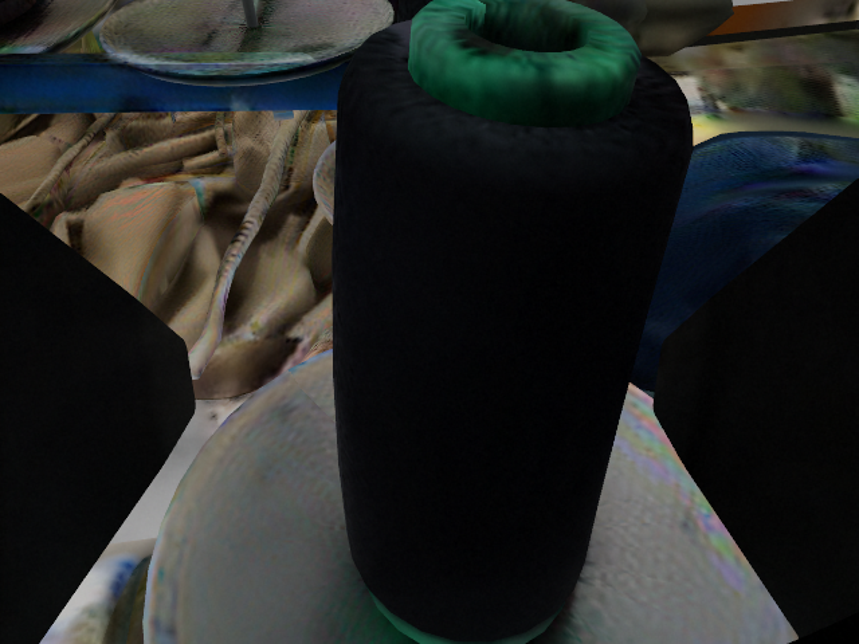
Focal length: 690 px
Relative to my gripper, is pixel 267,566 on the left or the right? left
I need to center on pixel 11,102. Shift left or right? left
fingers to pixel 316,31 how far ~24.6 cm
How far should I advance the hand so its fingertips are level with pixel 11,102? ~19.5 cm
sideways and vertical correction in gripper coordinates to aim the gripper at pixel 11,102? 16.4 cm left; 1.7 cm up
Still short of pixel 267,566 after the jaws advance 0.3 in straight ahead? yes
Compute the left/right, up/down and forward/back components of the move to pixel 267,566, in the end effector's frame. 3.2 cm left; 5.4 cm down; 1.8 cm forward
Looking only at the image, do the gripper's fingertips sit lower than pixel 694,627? no
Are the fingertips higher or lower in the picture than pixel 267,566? higher
